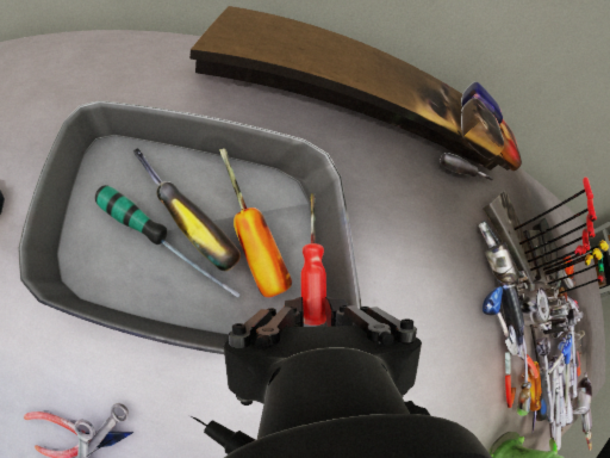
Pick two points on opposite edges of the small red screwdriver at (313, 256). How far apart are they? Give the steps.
True span ≈ 11.6 cm
Edges: (313, 193), (313, 325)
Span in the image = 325 − 193 = 132 px
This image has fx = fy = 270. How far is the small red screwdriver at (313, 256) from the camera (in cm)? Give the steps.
Depth = focal length × true span ÷ span in the image = 270 × 11.6 ÷ 132 = 23.7 cm
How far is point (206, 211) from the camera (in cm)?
28.6
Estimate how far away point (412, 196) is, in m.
0.407
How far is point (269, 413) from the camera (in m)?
0.062
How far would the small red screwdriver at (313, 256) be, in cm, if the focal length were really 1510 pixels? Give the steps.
Depth = focal length × true span ÷ span in the image = 1510 × 11.6 ÷ 132 = 132.7 cm
